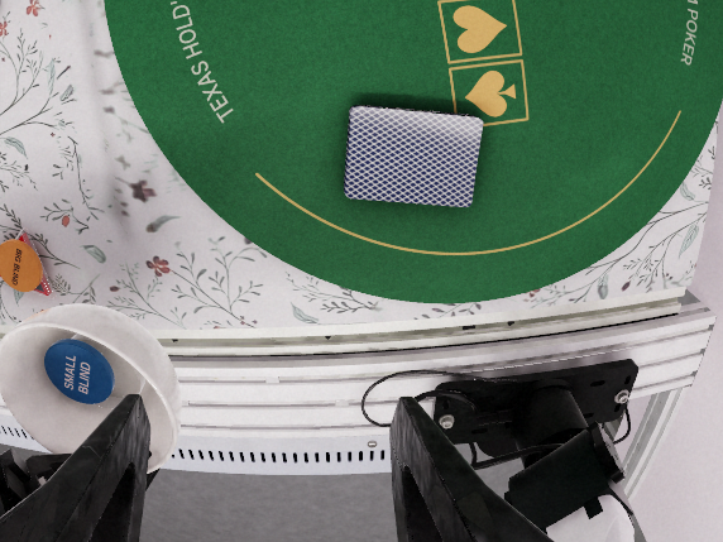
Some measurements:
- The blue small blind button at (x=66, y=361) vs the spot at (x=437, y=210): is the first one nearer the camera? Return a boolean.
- true
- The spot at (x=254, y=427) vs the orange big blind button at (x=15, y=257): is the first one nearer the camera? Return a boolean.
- false
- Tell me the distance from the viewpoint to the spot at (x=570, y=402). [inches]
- The spot at (x=570, y=402) appears at a camera distance of 14.8in.
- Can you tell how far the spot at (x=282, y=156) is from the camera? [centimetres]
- The distance from the camera to the spot at (x=282, y=156) is 31.6cm.
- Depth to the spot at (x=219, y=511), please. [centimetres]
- The spot at (x=219, y=511) lies at roughly 167.1cm from the camera.
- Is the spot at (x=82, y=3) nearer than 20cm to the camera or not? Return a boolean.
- false
